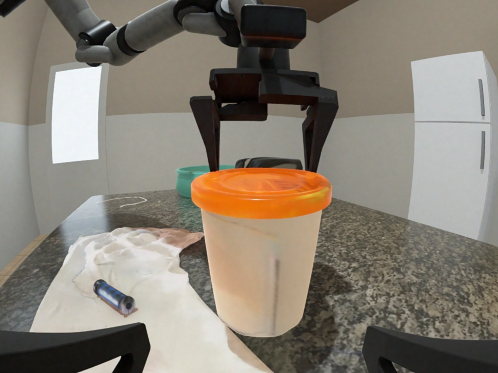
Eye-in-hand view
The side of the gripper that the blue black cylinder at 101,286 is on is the left.
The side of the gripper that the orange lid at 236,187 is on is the left.
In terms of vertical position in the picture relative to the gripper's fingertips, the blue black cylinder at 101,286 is further up.
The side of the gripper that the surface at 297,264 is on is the right.
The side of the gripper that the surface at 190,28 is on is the left.
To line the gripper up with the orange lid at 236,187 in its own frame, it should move 1.3 centimetres to the left and 6.1 centimetres up.
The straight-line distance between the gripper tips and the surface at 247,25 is 16.5 centimetres.
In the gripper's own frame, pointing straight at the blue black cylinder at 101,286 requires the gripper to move down.
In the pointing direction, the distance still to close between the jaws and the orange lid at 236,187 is 7.2 centimetres.
